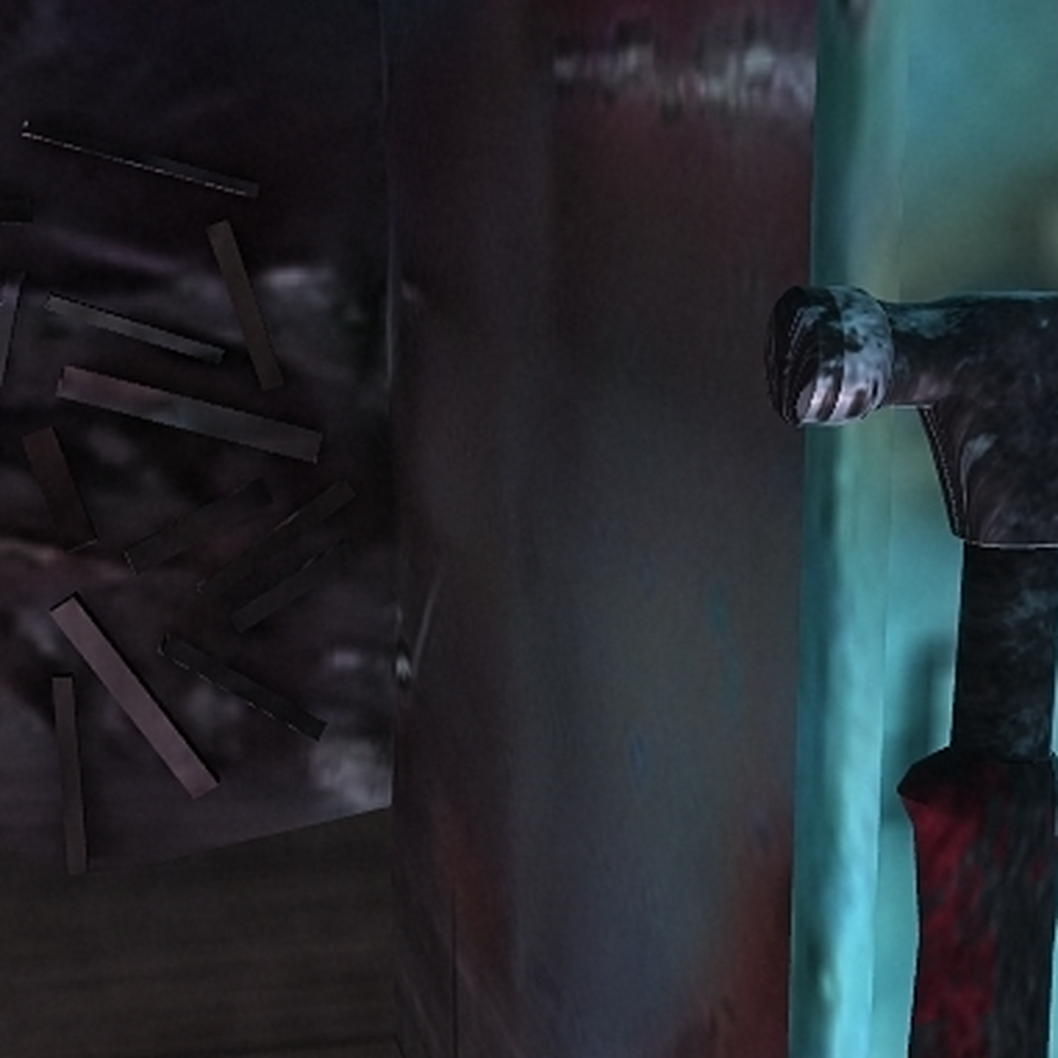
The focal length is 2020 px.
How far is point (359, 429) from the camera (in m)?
1.209
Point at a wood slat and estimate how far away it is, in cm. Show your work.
Position in the image: (212, 181)
Endpoints: (25, 127), (257, 191)
Span in pixels = sqrt((257 - 25)^2 + (191 - 127)^2) = 241 px
Real span ≈ 13.6 cm
Depth = focal length * real span / span in pixels = 2020 * 13.6 / 241 = 114.0 cm
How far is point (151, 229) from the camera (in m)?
1.142
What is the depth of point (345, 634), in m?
1.226
